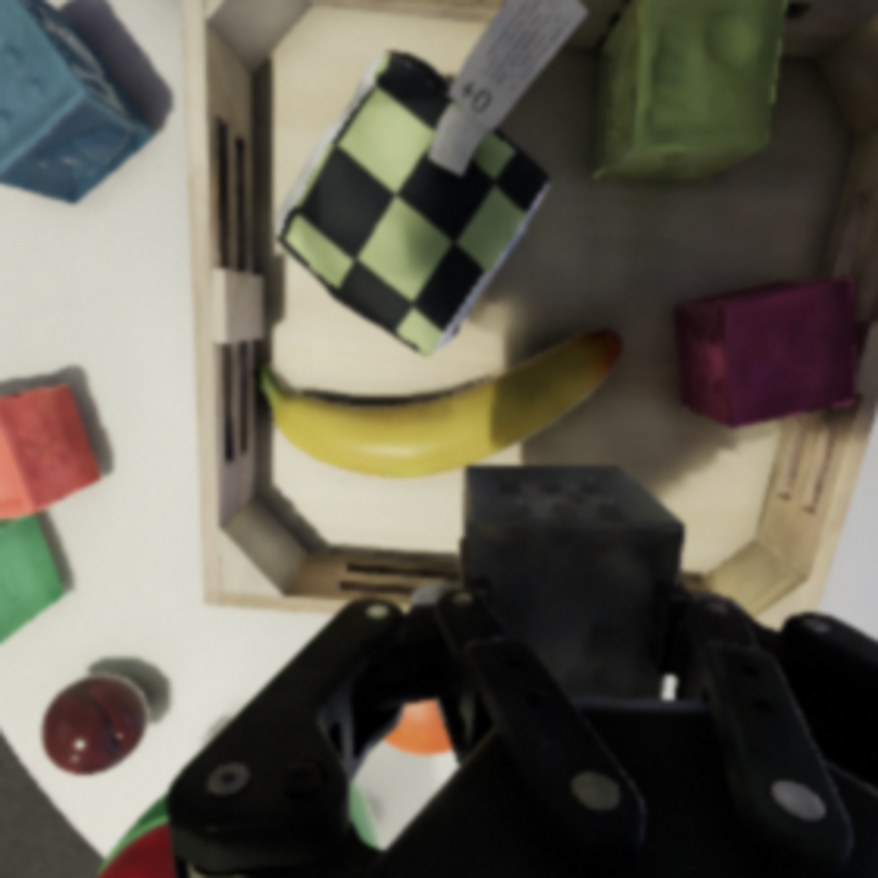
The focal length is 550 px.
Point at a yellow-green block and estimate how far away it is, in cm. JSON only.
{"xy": [676, 95], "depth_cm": 20.7}
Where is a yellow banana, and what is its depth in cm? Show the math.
Position in the image: (435, 448)
Endpoints: (278, 426), (587, 394)
Size in pixels = sqrt((587 - 278)^2 + (426 - 394)^2) = 311 px
Physical size: about 14.9 cm
Depth = focal length * physical size / size in pixels = 550 * 14.9 / 311 = 26.4 cm
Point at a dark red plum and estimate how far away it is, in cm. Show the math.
Position in the image: (101, 723)
Endpoints: (59, 690), (127, 758)
Size in pixels = sqrt((127 - 59)^2 + (758 - 690)^2) = 96 px
Physical size: about 5.4 cm
Depth = focal length * physical size / size in pixels = 550 * 5.4 / 96 = 30.9 cm
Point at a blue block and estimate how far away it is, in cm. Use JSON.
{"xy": [4, 67], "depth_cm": 20.9}
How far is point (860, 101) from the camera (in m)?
0.242
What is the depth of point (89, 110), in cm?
22.1
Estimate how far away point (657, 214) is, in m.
0.266
